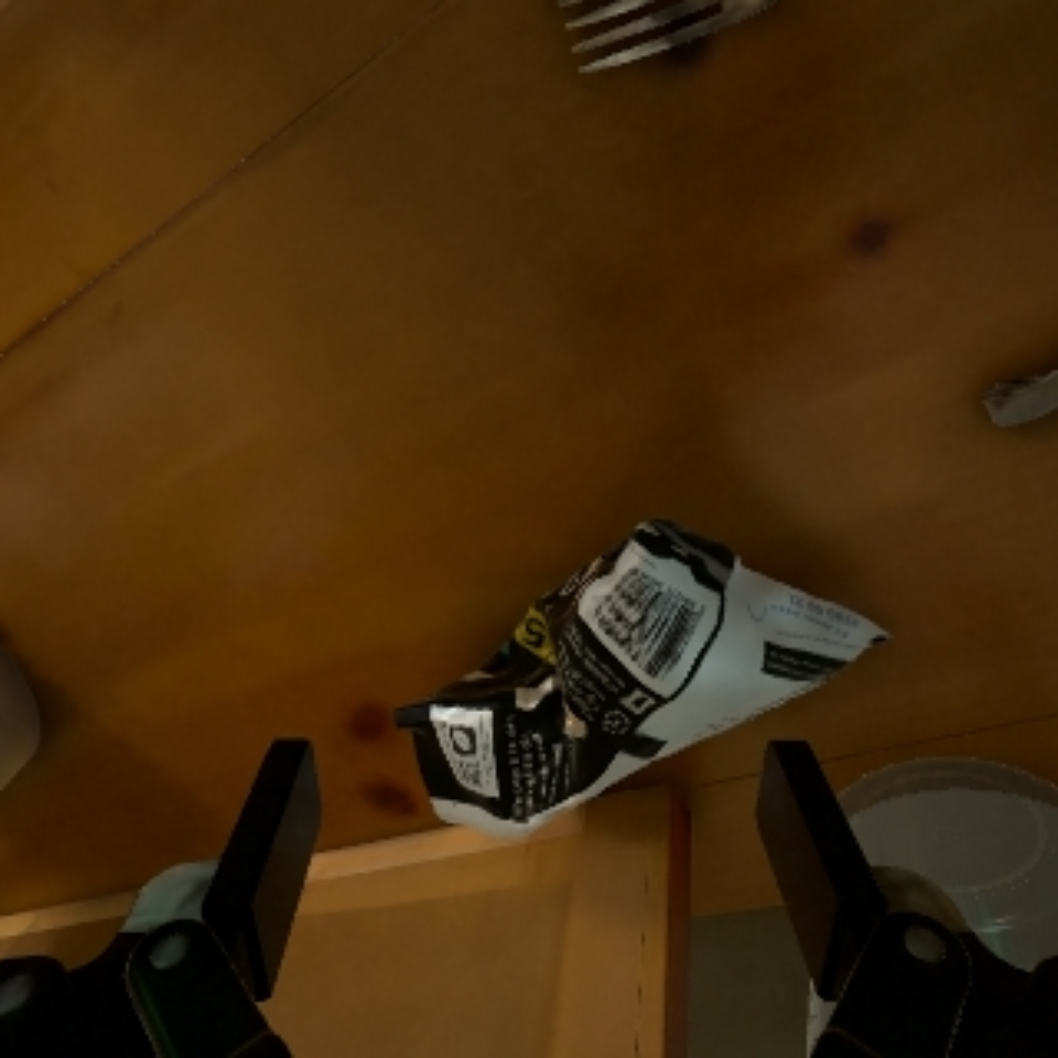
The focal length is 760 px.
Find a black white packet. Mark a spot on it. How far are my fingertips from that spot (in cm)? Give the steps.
Where the fingertips would meet: pixel (534, 727), depth ≈ 15.8 cm
Black white packet: pixel (738, 649), depth ≈ 22.6 cm
Forward = object depth - fingertip depth = 22.6 - 15.8 = 6.8 cm
Right of the fingertips ≈ 6.3 cm
Down from the fingertips ≈ -0.5 cm
Total distance = sqrt(forward^2 + right^2 + down^2) = sqrt(6.8^2 + 6.3^2 + (-0.5)^2) = 9.3 cm
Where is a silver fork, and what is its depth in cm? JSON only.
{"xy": [702, 28], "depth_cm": 20.4}
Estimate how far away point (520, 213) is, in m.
0.241
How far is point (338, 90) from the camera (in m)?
0.236
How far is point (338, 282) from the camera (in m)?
0.267
